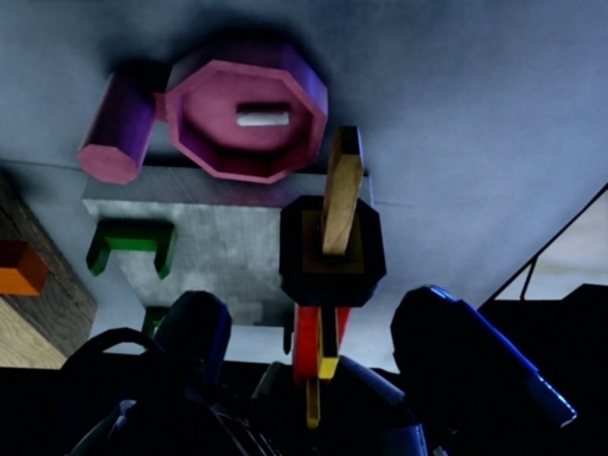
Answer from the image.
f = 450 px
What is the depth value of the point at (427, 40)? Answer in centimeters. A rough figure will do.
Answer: I'd estimate 15 cm.
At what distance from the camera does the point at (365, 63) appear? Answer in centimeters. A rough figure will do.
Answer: Roughly 16 cm.
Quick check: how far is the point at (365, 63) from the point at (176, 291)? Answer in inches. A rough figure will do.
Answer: My estimate is 7 in.
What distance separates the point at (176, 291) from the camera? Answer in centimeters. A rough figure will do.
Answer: Maybe 26 cm.
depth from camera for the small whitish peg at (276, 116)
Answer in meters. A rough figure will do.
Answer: Somewhere near 0.17 m.
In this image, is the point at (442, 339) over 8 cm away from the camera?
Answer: Yes.
